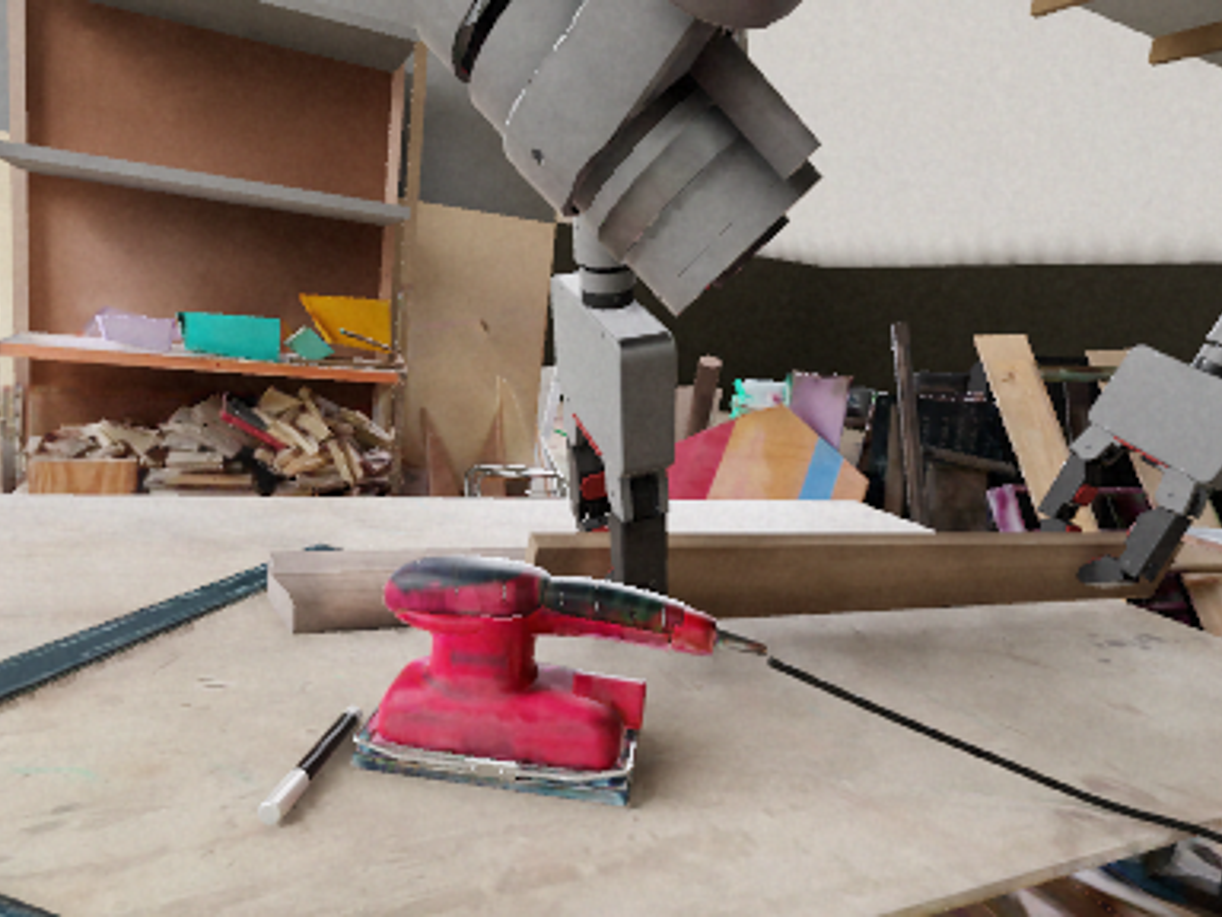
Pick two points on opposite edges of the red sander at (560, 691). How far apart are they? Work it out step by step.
Actual size ≈ 14.6 cm
Edge pixels: (544, 795), (578, 576)
Apparent size = √((578 − 544)² + (795 − 576)²) = 222 px
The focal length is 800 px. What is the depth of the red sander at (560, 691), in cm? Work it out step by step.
Depth = focal length × actual size / apparent size = 800 × 14.6 / 222 = 52.6 cm
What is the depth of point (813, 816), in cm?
55.0
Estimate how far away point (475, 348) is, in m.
2.615
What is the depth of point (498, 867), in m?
0.465
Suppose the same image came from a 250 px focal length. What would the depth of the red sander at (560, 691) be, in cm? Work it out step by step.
Depth = focal length × actual size / apparent size = 250 × 14.6 / 222 = 16.4 cm
